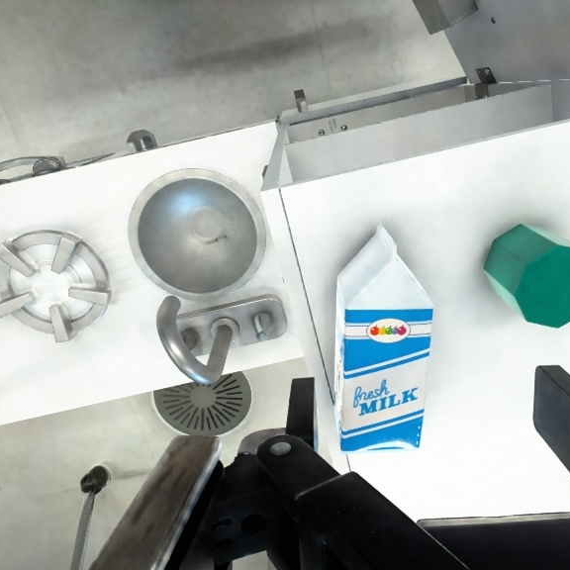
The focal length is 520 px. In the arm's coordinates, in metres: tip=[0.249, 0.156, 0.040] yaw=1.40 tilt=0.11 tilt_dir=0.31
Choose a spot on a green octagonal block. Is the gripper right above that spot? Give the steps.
Green octagonal block: at (544, 279)
Where the gripper would land: (388, 314)
Gap right in the image ~ 0.068 m
Gap up in the image ~ 0.011 m
Image right, in the arm's axes = (cos(yaw), sin(yaw)) = (cos(1.40), sin(1.40)) = (0.170, 0.985)
Image up, in the arm's axes = (-sin(yaw), cos(yaw)) = (-0.985, 0.170)
Move = gap right * image right + gap up * image up = 0.068 * (0.170, 0.985) + 0.011 * (-0.985, 0.170) = (0.001, 0.069) m
New position = tip + move = (0.249, 0.156) + (0.001, 0.069) = (0.250, 0.225) m
Distance to move = sqrt(0.001**2 + 0.069**2) = 0.069 m
Lined up (within 0.02 m)? 0.069 >= 0.02, so no
